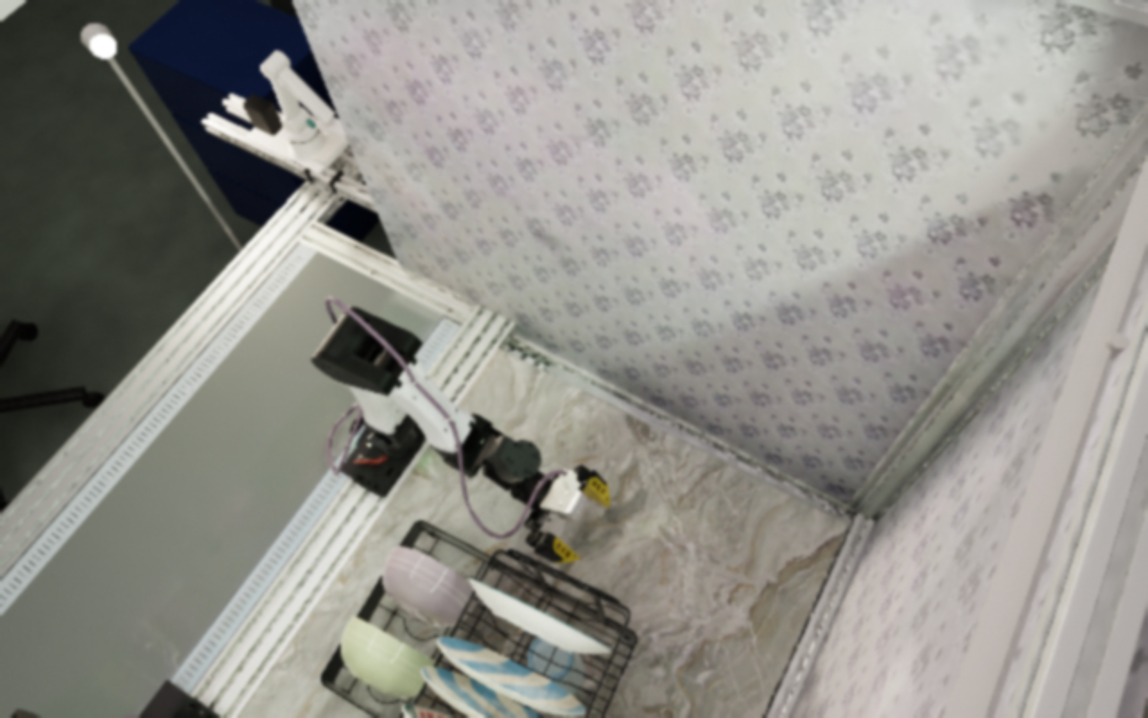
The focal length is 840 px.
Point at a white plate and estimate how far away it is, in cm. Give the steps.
Location: (533, 616)
Edge pixels: (475, 592), (598, 653)
Size in the image = sqrt((598 - 475)^2 + (653 - 592)^2) = 137 px
Actual size ≈ 16.7 cm
Distance = focal length * actual size / size in the image = 840 * 16.7 / 137 = 102.4 cm
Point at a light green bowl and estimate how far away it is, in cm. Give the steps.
Location: (393, 657)
Edge pixels: (369, 683), (394, 638)
Size in the image = sqrt((394 - 369)^2 + (683 - 638)^2) = 51 px
Actual size ≈ 7.6 cm
Distance = focal length * actual size / size in the image = 840 * 7.6 / 51 = 125.2 cm
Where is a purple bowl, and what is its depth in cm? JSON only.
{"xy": [442, 604], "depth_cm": 122.5}
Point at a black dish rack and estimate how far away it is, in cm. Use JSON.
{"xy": [628, 632], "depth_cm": 127.3}
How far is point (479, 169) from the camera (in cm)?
123.1
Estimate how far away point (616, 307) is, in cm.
134.8
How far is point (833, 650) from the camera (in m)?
1.201
